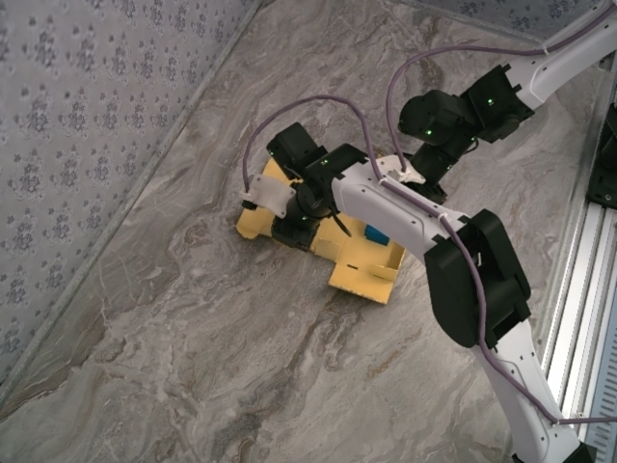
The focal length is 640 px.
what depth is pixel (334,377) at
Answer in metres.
0.971 m.
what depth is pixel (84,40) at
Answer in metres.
0.875 m.
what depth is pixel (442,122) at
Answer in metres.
0.891 m.
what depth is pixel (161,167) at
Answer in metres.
1.154 m.
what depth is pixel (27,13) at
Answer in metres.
0.755 m.
